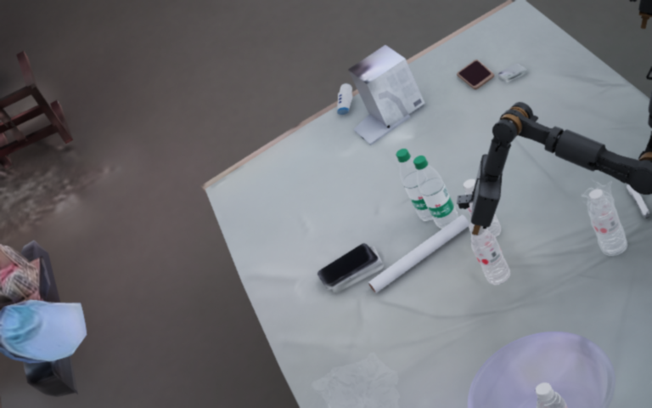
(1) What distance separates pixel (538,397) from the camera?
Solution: 2.51 metres
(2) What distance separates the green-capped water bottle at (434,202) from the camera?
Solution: 3.20 metres
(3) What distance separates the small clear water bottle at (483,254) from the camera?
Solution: 2.86 metres
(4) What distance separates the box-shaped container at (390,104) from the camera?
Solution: 3.67 metres
